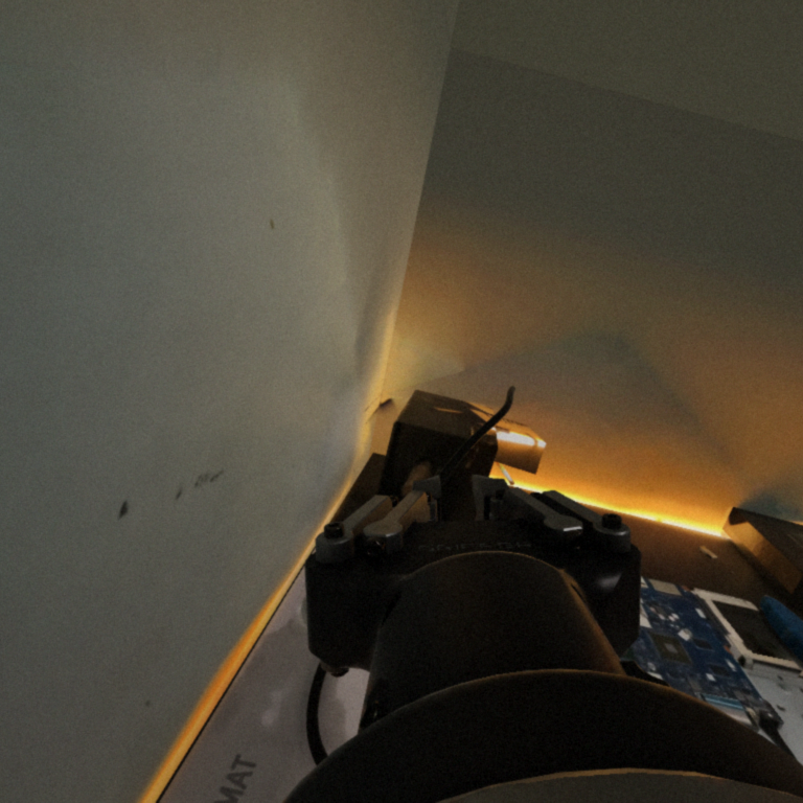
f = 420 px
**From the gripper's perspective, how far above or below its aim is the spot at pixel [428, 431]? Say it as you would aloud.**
three millimetres up

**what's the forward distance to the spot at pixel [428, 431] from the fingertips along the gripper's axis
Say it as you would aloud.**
one hundred fifty-two millimetres

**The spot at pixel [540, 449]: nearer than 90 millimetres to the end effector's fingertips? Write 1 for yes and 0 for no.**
0

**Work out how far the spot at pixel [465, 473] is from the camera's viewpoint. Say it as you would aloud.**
three hundred ninety-three millimetres

